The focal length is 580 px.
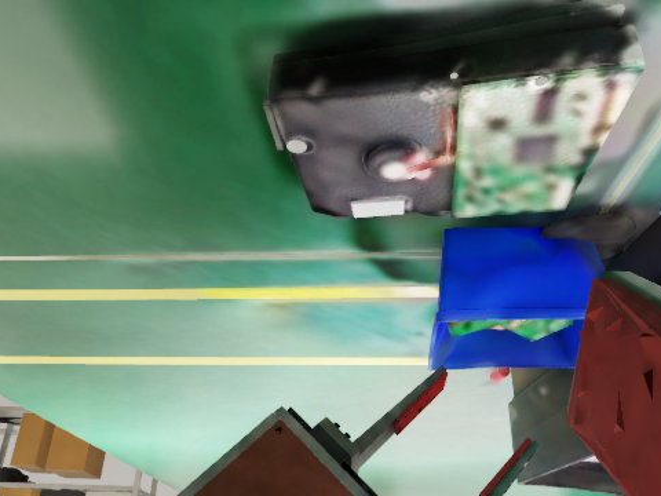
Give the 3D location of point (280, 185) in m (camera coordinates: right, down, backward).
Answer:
(-0.030, -0.037, -0.339)

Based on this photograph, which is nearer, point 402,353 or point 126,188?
point 126,188

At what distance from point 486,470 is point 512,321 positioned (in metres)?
0.882

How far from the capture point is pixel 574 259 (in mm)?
362

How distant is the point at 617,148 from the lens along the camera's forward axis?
0.310m

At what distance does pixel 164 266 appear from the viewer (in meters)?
0.428

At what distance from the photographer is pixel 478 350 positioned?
0.437 meters

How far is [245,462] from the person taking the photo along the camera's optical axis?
0.297 metres

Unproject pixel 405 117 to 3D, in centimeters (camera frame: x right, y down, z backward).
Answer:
(3.2, -5.7, -25.3)

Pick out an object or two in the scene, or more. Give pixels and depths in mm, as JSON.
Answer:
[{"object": "hard drive", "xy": [485, 135], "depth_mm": 253}]

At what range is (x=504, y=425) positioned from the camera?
2.735 ft

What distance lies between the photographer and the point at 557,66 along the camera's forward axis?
0.229 m

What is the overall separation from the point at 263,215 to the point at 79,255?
0.151 m

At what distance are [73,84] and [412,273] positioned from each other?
264mm

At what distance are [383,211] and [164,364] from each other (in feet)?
1.326

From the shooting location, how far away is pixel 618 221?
0.353 metres

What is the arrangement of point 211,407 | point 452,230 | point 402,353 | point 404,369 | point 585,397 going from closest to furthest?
point 585,397, point 452,230, point 402,353, point 404,369, point 211,407

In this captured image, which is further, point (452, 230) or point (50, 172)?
point (452, 230)
